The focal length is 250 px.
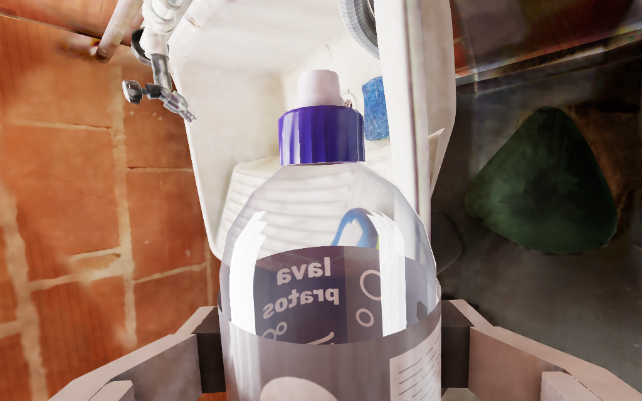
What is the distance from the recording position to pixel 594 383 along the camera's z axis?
0.047 meters

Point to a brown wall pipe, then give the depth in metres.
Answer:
(107, 47), 0.521 metres

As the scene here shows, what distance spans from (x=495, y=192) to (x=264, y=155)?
70.6 cm

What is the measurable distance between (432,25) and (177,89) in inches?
20.82

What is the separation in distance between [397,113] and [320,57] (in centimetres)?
43.7

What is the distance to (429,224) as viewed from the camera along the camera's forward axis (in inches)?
9.82

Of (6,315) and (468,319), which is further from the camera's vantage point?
(6,315)

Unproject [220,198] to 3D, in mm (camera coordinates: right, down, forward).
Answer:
(-247, -5, 623)

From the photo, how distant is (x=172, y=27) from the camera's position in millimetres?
317

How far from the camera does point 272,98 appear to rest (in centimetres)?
69.4

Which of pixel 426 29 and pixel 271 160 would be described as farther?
pixel 271 160

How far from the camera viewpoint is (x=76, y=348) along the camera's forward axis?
0.587 m

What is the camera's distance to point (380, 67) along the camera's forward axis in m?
0.491

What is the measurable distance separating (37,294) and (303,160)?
2.603 feet

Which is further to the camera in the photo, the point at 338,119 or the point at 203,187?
the point at 203,187

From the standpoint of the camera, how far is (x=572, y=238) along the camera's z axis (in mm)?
690

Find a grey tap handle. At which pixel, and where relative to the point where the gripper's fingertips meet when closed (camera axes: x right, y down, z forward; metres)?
(133,86), offset (-0.232, -0.180, 0.221)

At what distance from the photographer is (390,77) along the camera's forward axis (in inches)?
8.55

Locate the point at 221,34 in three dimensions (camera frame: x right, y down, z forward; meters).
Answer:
(-0.181, -0.301, 0.461)
